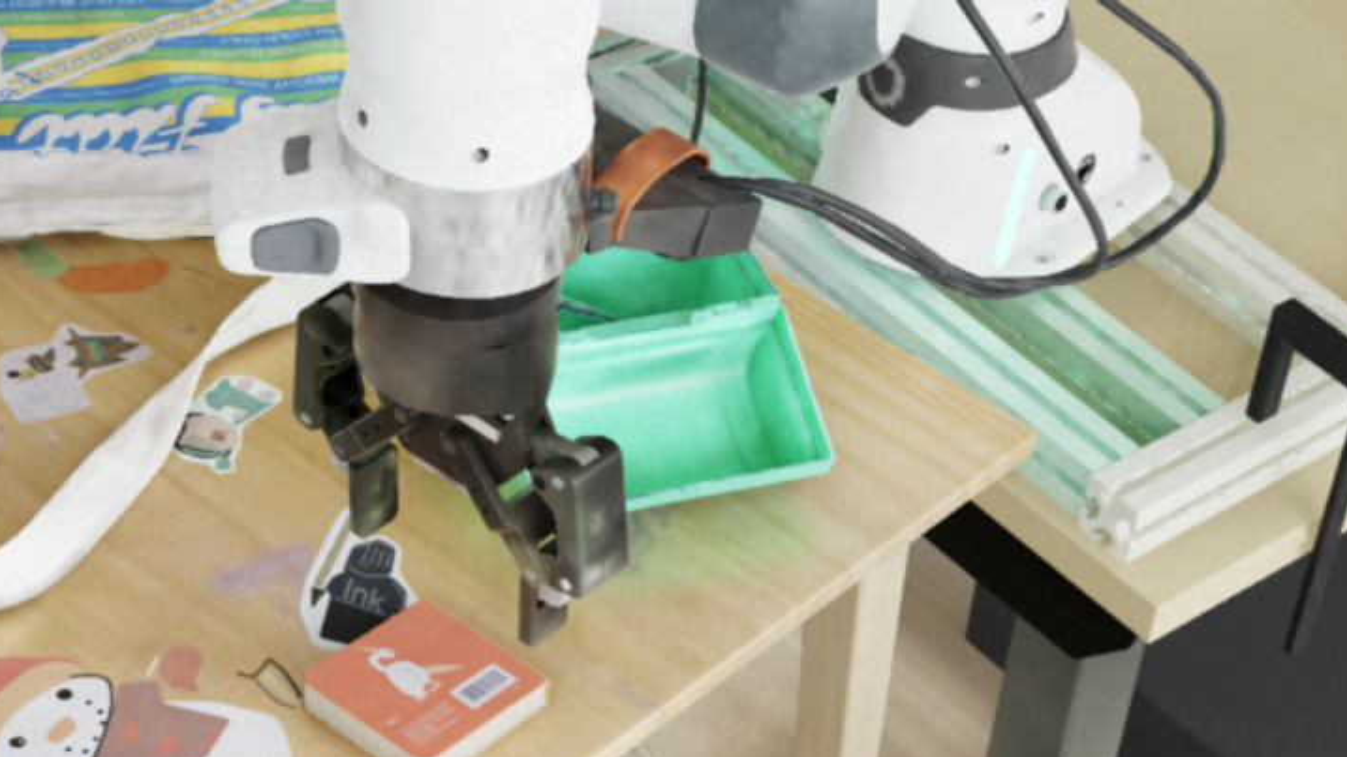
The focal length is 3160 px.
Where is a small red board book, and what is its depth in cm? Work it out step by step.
Position in the image: (479, 692)
Edge pixels: (351, 643), (493, 741)
Size in pixels = sqrt((493 - 351)^2 + (741 - 643)^2) = 173 px
Actual size ≈ 7.1 cm
Distance from the camera = focal length * actual size / size in pixels = 3160 * 7.1 / 173 = 129.7 cm
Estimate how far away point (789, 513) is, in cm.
138.9
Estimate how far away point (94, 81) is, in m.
1.527
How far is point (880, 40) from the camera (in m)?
1.100
